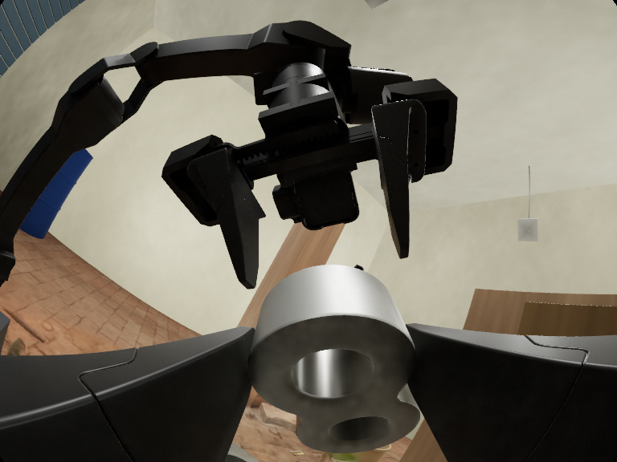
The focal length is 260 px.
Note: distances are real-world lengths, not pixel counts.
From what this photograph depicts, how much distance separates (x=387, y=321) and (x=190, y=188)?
16.0 cm

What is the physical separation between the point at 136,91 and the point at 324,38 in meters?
0.245

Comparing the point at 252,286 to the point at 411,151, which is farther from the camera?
the point at 411,151

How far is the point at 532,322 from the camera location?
0.426 meters

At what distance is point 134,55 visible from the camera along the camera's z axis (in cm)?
21.3

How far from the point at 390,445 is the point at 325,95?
1319 mm

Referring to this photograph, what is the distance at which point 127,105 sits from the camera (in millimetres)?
262

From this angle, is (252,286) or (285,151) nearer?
(252,286)

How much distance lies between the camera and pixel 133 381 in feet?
0.068

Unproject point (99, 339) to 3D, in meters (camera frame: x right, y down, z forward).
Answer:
(-1.089, 0.566, 0.984)

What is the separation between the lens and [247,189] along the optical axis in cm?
15.4

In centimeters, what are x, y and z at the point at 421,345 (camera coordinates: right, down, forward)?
(2.6, 2.6, 5.2)

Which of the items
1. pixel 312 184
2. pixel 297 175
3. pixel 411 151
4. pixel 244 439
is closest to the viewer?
pixel 411 151

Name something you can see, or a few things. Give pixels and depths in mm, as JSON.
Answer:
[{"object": "figure eight bushing", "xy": [346, 364], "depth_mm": 70}]

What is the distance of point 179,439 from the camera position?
1.00 inches

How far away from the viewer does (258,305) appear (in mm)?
1504

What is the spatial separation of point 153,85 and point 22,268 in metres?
1.642

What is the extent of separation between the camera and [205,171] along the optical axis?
0.133 meters
